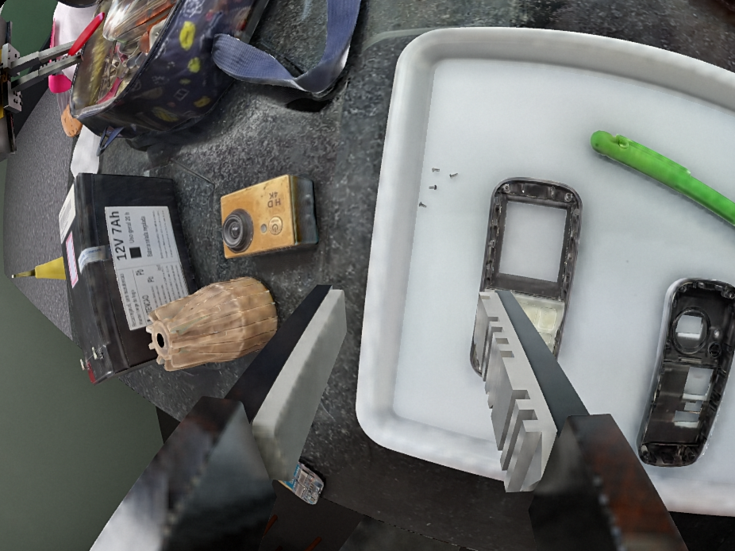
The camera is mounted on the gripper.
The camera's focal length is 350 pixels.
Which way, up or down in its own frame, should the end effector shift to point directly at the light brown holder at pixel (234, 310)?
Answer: down
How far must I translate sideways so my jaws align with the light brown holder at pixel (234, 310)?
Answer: left: 0.110 m
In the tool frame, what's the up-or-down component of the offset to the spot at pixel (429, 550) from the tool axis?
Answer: down: 0.410 m
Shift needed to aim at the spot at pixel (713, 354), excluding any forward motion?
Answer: right: 0.158 m, then down: 0.043 m
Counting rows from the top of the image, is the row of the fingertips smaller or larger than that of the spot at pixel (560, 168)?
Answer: larger
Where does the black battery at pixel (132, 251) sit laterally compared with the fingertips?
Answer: left: 0.211 m
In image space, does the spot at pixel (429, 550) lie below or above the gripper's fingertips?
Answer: below
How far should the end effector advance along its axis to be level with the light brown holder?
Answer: 0.103 m
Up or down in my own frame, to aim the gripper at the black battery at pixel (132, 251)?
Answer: down
